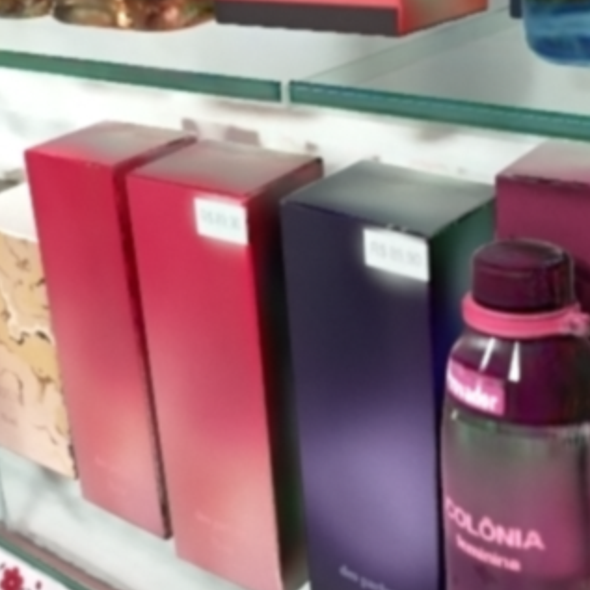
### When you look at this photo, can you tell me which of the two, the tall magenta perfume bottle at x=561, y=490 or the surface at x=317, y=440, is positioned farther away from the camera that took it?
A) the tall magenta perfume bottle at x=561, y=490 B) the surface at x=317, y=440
B

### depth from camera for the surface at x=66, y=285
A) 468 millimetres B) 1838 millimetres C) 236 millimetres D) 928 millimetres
A

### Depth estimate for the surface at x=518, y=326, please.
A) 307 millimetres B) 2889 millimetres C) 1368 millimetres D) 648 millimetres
A

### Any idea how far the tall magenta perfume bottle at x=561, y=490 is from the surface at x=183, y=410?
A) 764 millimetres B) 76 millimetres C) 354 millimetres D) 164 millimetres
D

